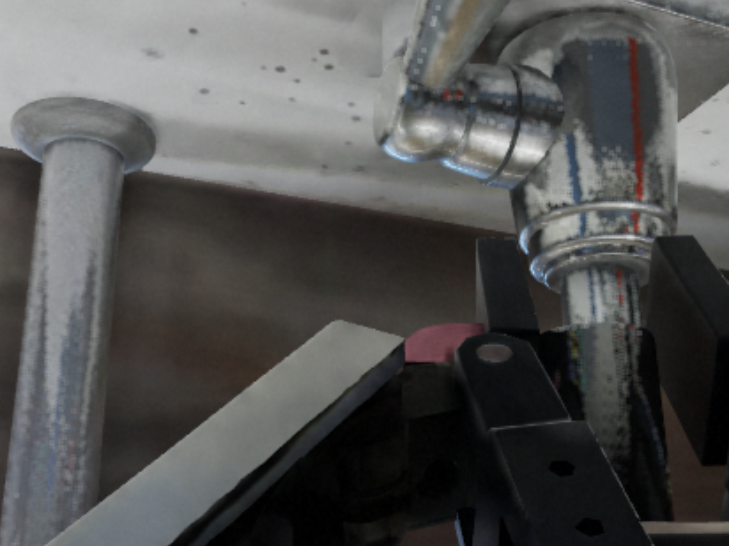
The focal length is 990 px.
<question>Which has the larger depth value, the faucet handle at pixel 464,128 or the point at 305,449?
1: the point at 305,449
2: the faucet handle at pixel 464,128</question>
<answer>2</answer>
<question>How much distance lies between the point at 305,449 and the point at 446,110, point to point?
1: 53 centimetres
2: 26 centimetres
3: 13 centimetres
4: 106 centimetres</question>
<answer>3</answer>
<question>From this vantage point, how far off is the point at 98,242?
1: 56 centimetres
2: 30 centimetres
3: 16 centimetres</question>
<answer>2</answer>
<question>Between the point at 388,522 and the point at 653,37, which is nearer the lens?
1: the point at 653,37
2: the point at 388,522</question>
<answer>2</answer>
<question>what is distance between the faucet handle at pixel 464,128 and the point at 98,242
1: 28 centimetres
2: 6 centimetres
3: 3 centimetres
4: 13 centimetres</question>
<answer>4</answer>
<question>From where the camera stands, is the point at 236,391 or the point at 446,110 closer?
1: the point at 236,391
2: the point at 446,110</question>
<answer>2</answer>
